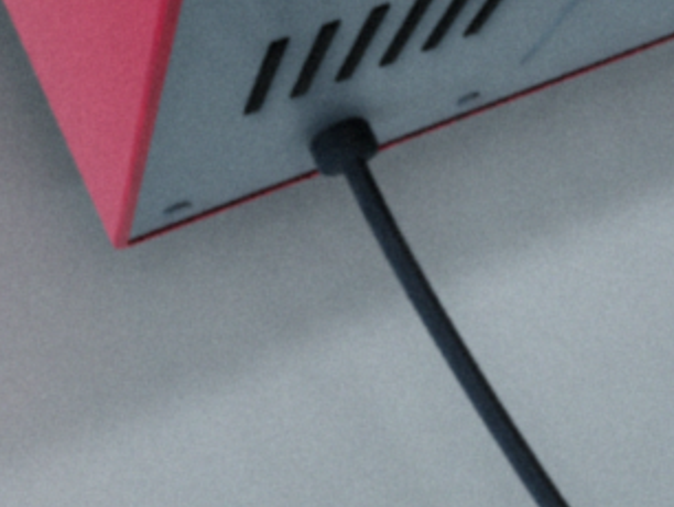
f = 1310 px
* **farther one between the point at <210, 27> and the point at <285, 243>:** the point at <285, 243>
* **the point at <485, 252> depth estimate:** 295mm
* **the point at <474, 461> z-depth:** 281mm
